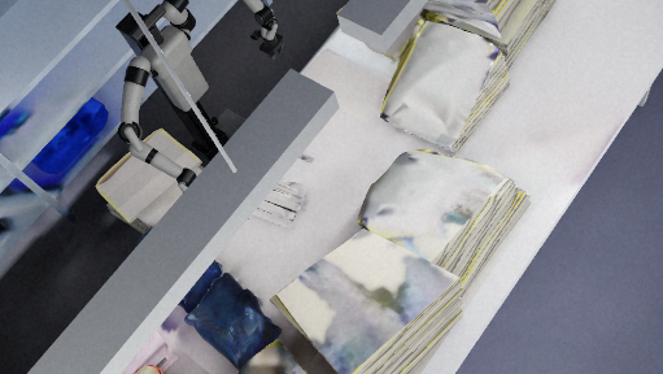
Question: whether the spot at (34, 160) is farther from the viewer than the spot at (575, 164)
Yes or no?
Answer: Yes.

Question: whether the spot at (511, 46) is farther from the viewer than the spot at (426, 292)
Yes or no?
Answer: Yes.

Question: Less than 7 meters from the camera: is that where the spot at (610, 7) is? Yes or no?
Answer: Yes.

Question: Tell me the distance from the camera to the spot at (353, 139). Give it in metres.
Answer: ~3.06 meters.

